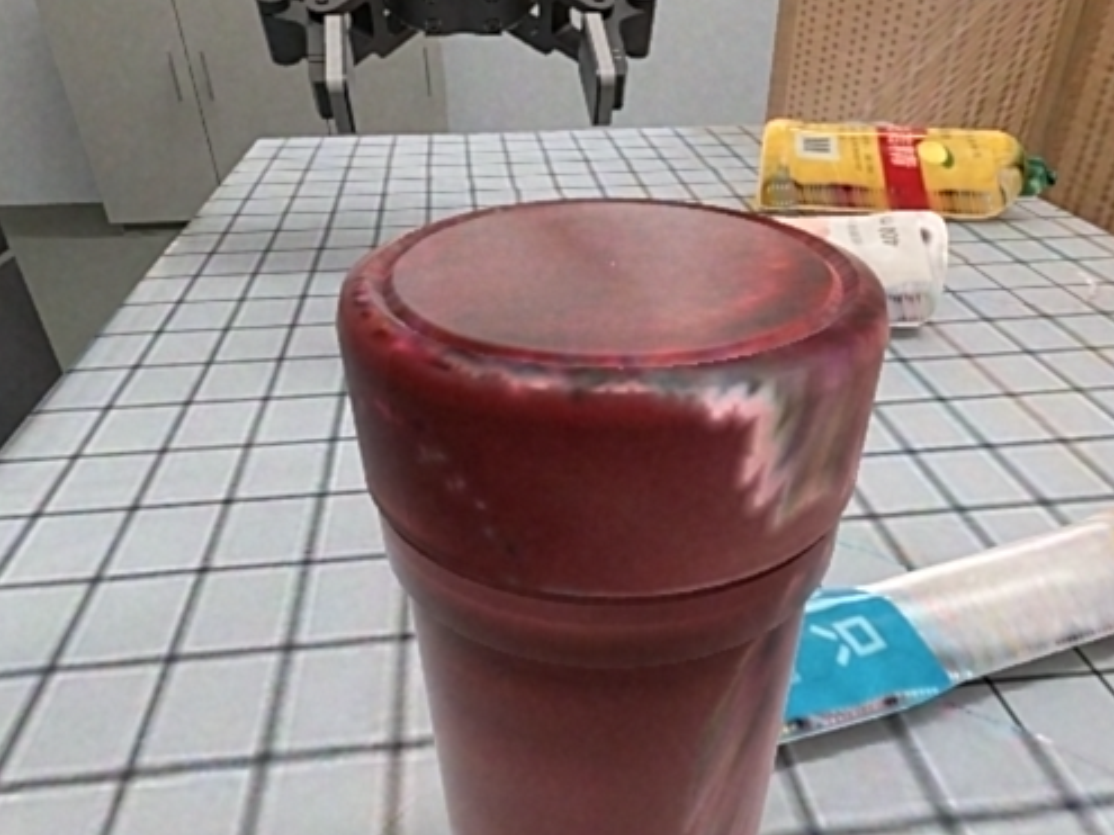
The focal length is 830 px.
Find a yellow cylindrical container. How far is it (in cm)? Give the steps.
Pixel: (791, 174)
Opposite edges: (761, 163), (1025, 175)
Span in pixels = √((1025 - 761)² + (175 - 163)²) = 264 px
True span ≈ 20.2 cm
Distance = focal length · true span / span in pixels = 830 · 20.2 / 264 = 63.5 cm
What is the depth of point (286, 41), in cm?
30.7
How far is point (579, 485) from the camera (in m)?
0.076
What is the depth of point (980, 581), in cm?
25.4
